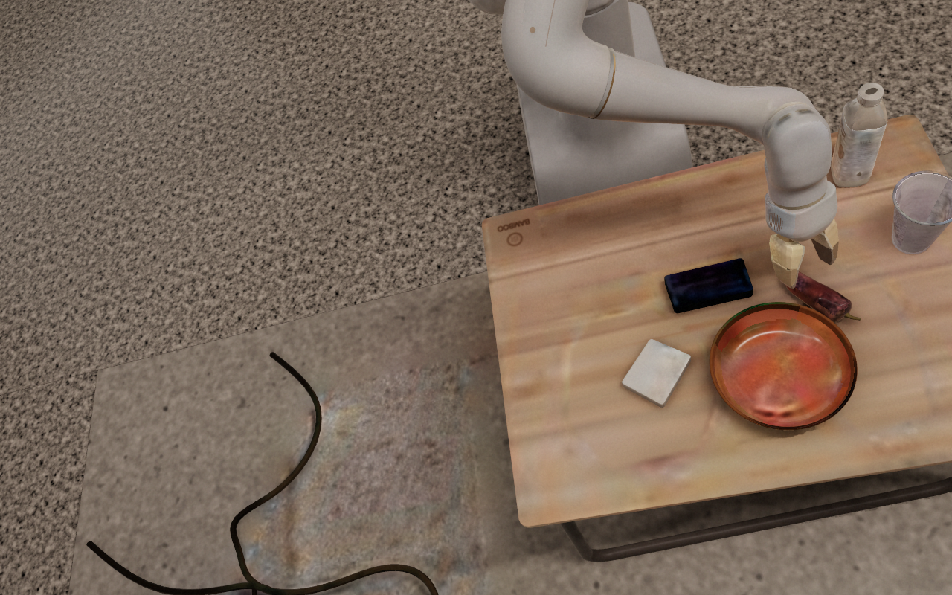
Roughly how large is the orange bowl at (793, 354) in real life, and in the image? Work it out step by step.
Actual size ≈ 20.3 cm
Edges: (783, 301), (783, 429)
Size in the image = 429 - 301 = 128 px
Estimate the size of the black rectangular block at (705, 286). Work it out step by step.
Actual size ≈ 13.3 cm
Edges: (668, 295), (748, 276)
Size in the image = √((748 - 668)² + (295 - 276)²) = 82 px
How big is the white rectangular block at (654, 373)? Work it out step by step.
Actual size ≈ 9.7 cm
Edges: (641, 397), (670, 346)
Size in the image = √((670 - 641)² + (397 - 346)²) = 59 px
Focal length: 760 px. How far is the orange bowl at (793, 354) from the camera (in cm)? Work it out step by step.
Depth = focal length × actual size / size in the image = 760 × 20.3 / 128 = 120.5 cm
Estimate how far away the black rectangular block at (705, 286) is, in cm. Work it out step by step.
Depth = focal length × actual size / size in the image = 760 × 13.3 / 82 = 123.3 cm
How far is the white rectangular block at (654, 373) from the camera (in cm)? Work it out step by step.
Depth = focal length × actual size / size in the image = 760 × 9.7 / 59 = 124.9 cm
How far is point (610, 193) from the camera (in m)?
1.435
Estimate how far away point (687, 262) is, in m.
1.327
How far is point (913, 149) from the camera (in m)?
1.315
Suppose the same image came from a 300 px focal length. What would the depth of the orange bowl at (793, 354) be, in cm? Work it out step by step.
Depth = focal length × actual size / size in the image = 300 × 20.3 / 128 = 47.6 cm
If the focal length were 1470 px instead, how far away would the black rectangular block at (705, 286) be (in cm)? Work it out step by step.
Depth = focal length × actual size / size in the image = 1470 × 13.3 / 82 = 238.4 cm
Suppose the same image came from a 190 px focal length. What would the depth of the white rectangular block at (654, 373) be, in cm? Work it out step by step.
Depth = focal length × actual size / size in the image = 190 × 9.7 / 59 = 31.2 cm
